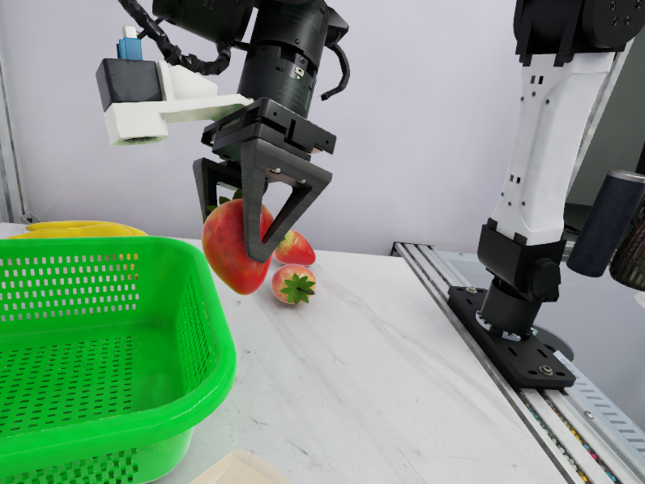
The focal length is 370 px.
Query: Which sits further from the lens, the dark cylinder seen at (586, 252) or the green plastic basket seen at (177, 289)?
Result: The dark cylinder.
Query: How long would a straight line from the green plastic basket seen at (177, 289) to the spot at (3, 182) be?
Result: 473 millimetres.
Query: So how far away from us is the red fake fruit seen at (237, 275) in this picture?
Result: 247 millimetres.
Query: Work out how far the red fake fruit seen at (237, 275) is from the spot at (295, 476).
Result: 178 millimetres.
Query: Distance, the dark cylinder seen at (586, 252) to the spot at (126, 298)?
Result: 837 millimetres.
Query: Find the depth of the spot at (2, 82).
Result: 581 millimetres.
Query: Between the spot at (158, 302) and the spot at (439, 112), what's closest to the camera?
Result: The spot at (158, 302).
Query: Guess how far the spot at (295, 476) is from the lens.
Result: 303 millimetres.
